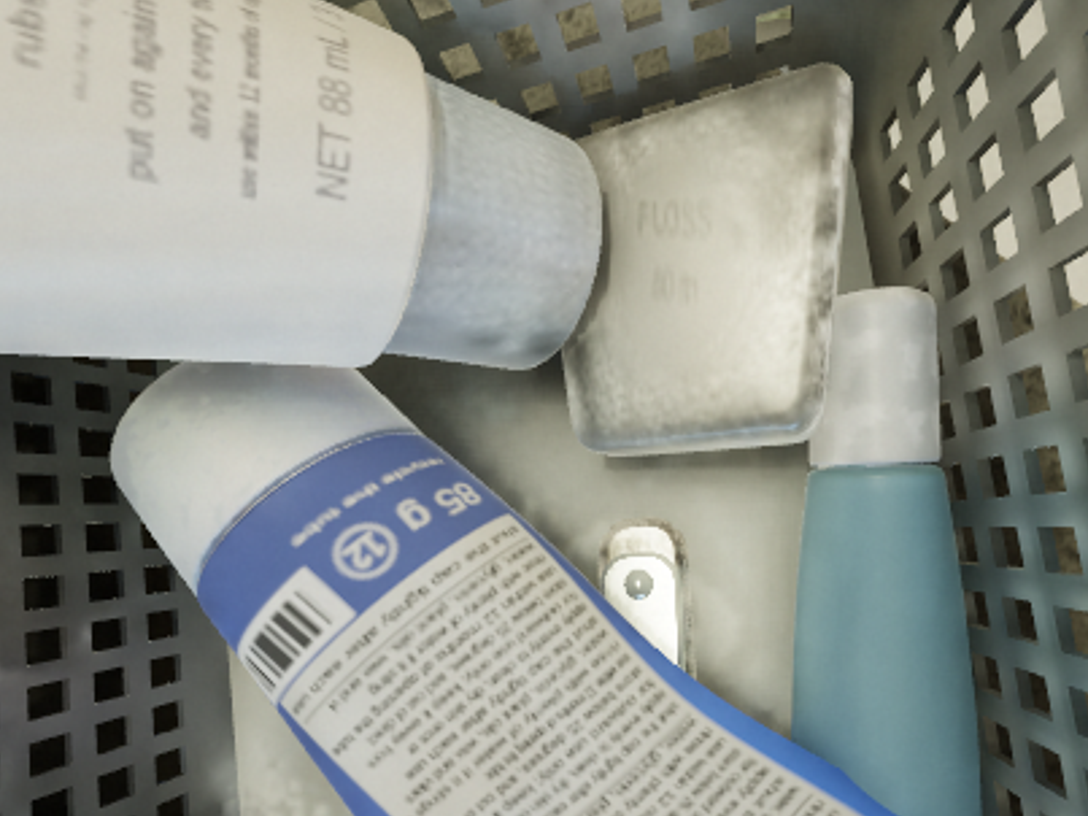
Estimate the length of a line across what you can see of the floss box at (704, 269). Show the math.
Physical size ≈ 4.8 cm
Edges: (693, 450), (716, 94)
Apparent size = √((716 − 693)² + (450 − 94)²) = 357 px
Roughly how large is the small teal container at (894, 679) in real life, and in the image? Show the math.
Physical size ≈ 6.9 cm
Edges: (863, 292), (888, 810)
Apparent size = √((888 − 863)² + (810 − 292)²) = 519 px
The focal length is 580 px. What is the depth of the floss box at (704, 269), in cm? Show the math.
Distance = focal length × physical size / apparent size = 580 × 4.8 / 357 = 7.8 cm
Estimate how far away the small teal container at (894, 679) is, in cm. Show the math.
Distance = focal length × physical size / apparent size = 580 × 6.9 / 519 = 7.7 cm
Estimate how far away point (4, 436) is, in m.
0.092
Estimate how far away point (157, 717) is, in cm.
11.6
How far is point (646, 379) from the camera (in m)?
0.080
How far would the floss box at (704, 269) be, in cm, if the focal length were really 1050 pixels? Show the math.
Distance = focal length × physical size / apparent size = 1050 × 4.8 / 357 = 14.1 cm
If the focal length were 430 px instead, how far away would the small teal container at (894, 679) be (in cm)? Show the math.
Distance = focal length × physical size / apparent size = 430 × 6.9 / 519 = 5.7 cm
